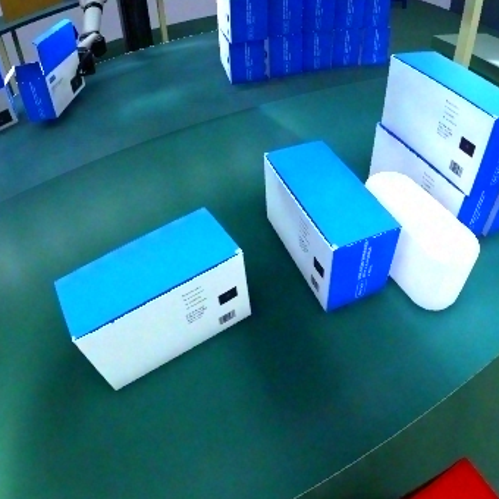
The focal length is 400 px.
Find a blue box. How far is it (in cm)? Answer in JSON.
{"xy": [336, 250], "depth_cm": 38.5}
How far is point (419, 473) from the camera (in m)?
1.003
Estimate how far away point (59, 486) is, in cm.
31.6
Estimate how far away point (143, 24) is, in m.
1.248
